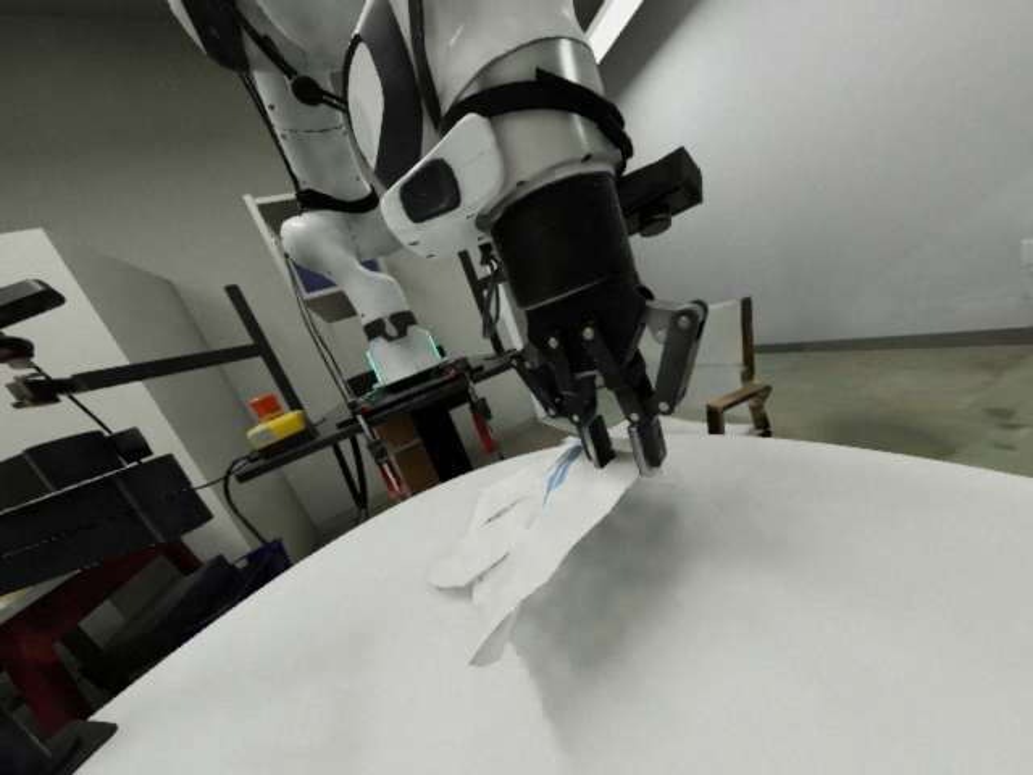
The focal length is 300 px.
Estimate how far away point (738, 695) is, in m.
0.160
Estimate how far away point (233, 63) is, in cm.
36.4
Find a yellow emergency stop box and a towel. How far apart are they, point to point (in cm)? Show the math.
Yellow emergency stop box: at (292, 428), depth: about 52.3 cm
Towel: at (523, 559), depth: about 17.7 cm
Offset across the image: about 39.7 cm
Depth offset = 52.3 - 17.7 = 34.6 cm
Distance = sqrt(offset across the image^2 + depth offset^2) = sqrt(39.7^2 + 34.6^2) = 52.7 cm
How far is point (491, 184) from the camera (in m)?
0.140
